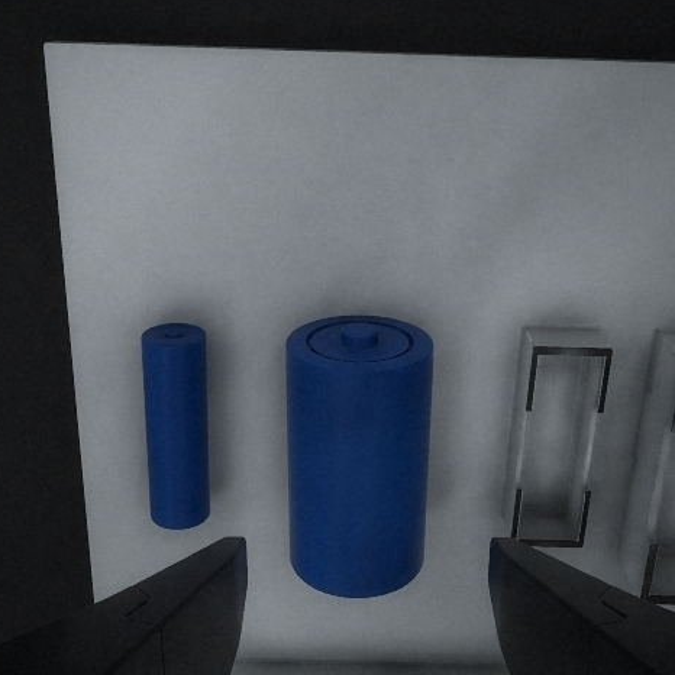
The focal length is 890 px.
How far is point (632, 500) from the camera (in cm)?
22.9
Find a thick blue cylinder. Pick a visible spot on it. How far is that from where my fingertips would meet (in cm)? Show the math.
Where the fingertips would meet: at (368, 553), depth ≈ 16.9 cm
Thick blue cylinder: at (375, 383), depth ≈ 18.5 cm
Ahead = object depth - fingertip depth = 18.5 - 16.9 = 1.6 cm
Right of the fingertips ≈ 0.2 cm
Down from the fingertips ≈ -3.1 cm
Straight-line distance = √(ahead² + right² + down²) = √(1.6² + 0.2² + (-3.1)²) = 3.5 cm
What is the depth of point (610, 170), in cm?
20.2
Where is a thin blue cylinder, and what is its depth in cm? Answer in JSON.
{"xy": [177, 349], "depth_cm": 20.2}
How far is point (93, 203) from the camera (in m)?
0.205
